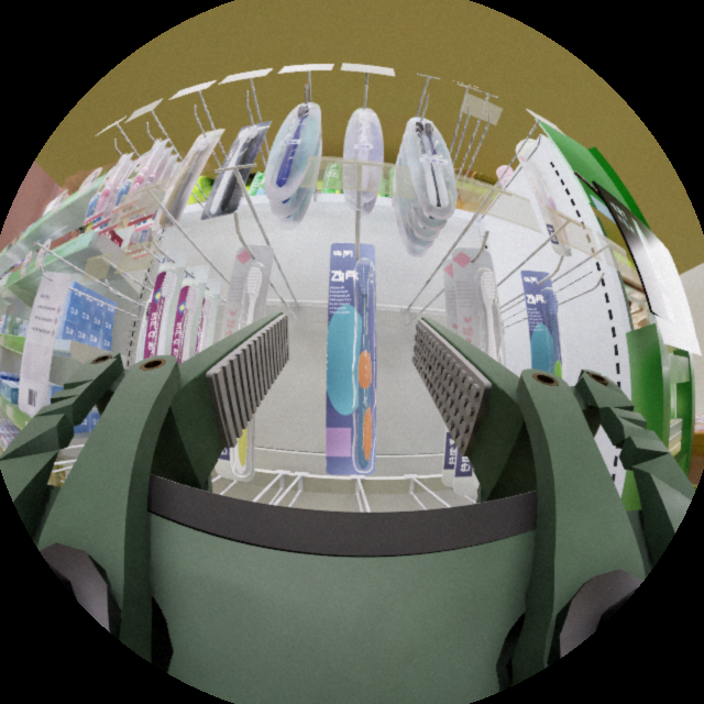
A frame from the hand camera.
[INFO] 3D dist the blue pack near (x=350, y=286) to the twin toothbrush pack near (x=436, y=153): 24.1 cm
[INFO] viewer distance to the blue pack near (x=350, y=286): 23.3 cm
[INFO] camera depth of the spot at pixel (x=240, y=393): 6.4 cm
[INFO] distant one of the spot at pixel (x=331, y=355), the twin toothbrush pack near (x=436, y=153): the twin toothbrush pack near (x=436, y=153)
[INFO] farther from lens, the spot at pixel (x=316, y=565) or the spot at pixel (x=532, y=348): the spot at pixel (x=532, y=348)
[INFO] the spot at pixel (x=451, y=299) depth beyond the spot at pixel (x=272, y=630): 23.3 cm
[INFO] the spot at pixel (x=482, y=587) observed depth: 1.2 cm
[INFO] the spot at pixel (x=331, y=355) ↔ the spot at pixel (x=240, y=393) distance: 16.0 cm
